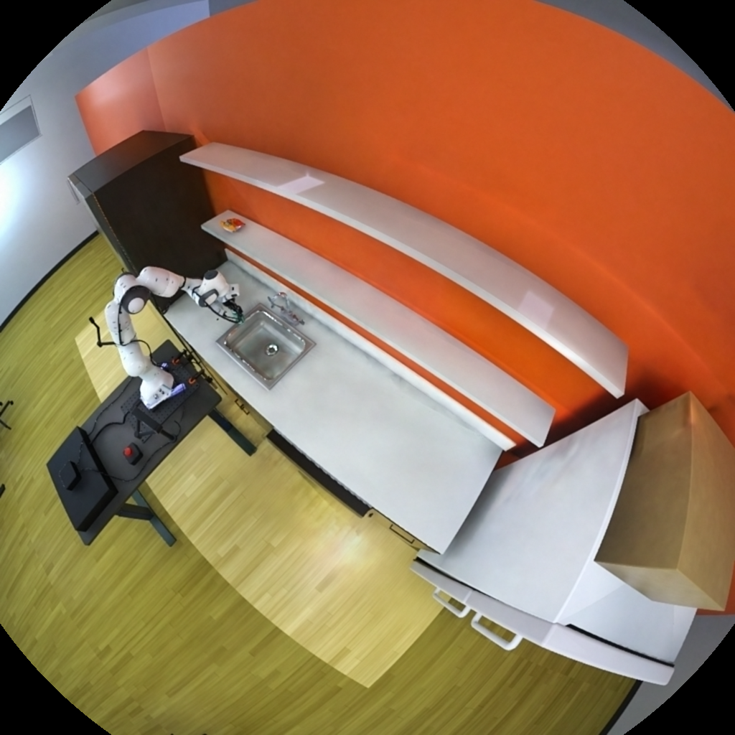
Input: Verify: the surface at (474, 595) has smaller depth from the camera than the surface at (164, 308). Return a boolean.
Output: true
Input: The surface at (464, 92) or the surface at (347, 307): which one is farther away from the camera?
Output: surface at (347, 307)
Input: Which is further off, the surface at (353, 319) or the surface at (662, 459)?
Output: surface at (353, 319)
Input: Is distance camera to the surface at (265, 311) smaller than 400 cm? Return a boolean.
Output: true
Input: distance from the surface at (164, 308) to the surface at (474, 595)? Report lengths in cm.
Output: 226.8
